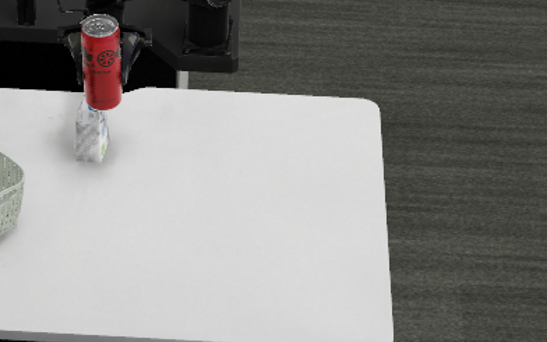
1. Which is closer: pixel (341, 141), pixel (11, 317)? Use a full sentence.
Of pixel (341, 141) and pixel (11, 317), the shallower in depth is pixel (11, 317).
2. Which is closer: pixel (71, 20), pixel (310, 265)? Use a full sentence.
Of pixel (71, 20) and pixel (310, 265), the shallower in depth is pixel (310, 265).
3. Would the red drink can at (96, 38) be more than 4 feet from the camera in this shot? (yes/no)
Yes.
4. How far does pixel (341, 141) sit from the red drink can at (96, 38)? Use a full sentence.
Taking depth into account, the red drink can at (96, 38) and pixel (341, 141) are 1.6 feet apart.
